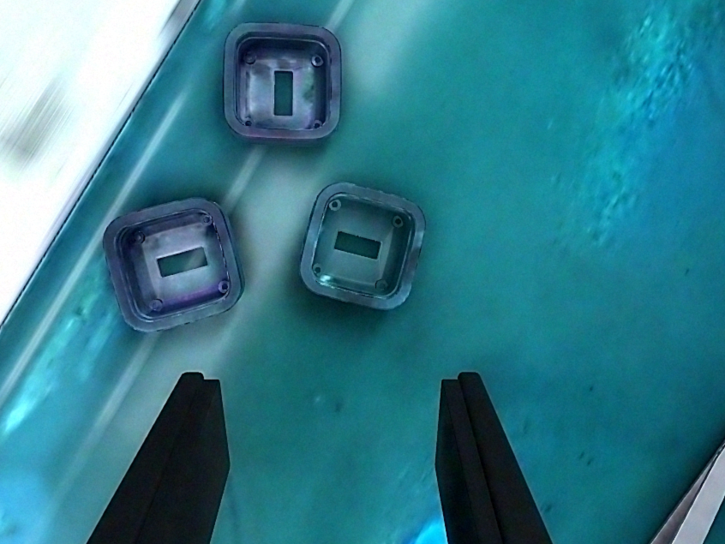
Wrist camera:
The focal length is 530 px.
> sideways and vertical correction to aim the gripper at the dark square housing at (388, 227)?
1.4 cm to the right and 1.4 cm up
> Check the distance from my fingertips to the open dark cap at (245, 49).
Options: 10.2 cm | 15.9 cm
10.2 cm
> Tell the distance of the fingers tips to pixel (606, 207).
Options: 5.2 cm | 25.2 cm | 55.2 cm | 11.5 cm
11.5 cm
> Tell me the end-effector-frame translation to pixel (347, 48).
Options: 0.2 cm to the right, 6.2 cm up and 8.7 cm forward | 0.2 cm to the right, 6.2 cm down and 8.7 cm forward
0.2 cm to the right, 6.2 cm up and 8.7 cm forward
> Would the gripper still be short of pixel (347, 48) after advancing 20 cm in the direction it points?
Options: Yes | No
No
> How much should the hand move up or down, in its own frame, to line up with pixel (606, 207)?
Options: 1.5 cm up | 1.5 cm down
1.5 cm up
